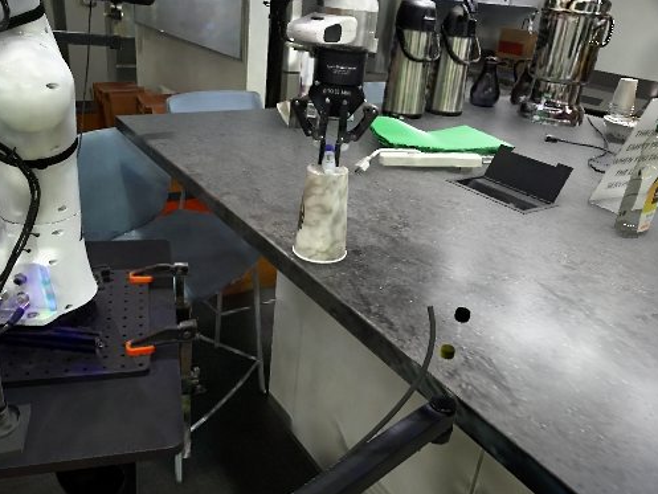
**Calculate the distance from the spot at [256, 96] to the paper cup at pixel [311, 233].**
1746 mm

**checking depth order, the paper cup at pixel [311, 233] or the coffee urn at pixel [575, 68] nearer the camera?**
the paper cup

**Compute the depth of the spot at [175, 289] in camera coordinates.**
1055 mm

